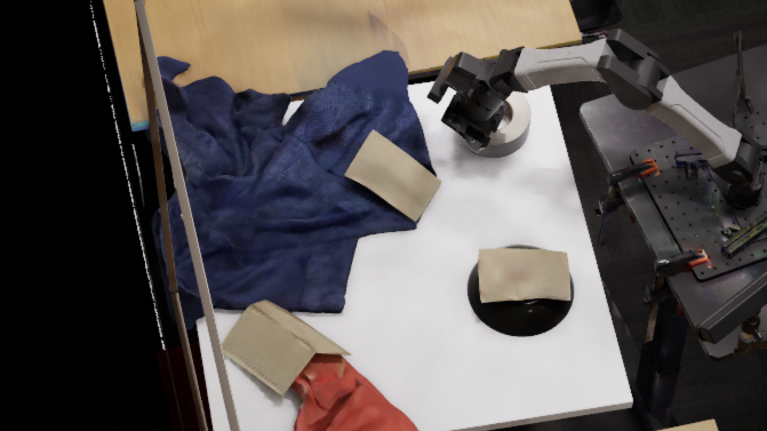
[INFO] the brown paper near column 545, row 269 camera range (feet): 14.3
[INFO] distance camera to the beige folded paper near column 281, row 338 (feet): 14.2
[INFO] distance from the brown paper near column 545, row 269 to the beige folded paper near column 281, row 338 (feet): 1.7
[INFO] the brown paper near column 545, row 269 span (feet): 0.5
